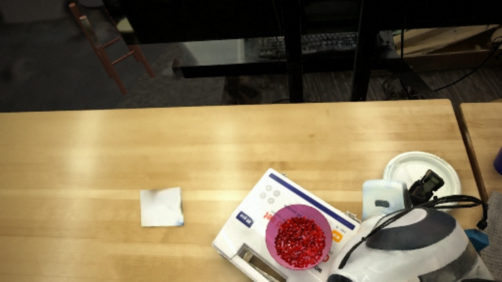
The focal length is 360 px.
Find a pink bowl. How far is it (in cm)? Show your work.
Position in the image: (323, 221)
Endpoints: (265, 236), (332, 236)
Apparent span = 332 - 265 = 67 px
Real span ≈ 12.0 cm
Distance from the camera = focal length × real span / apparent span = 360 × 12.0 / 67 = 64.5 cm
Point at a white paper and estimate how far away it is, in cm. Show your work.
Position in the image: (171, 209)
Endpoints: (141, 209), (182, 206)
Apparent span = √((182 - 141)² + (209 - 206)²) = 41 px
Real span ≈ 9.9 cm
Distance from the camera = focal length × real span / apparent span = 360 × 9.9 / 41 = 86.9 cm
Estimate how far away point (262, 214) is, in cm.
73.3
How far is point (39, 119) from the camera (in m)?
1.087
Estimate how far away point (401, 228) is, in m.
0.435
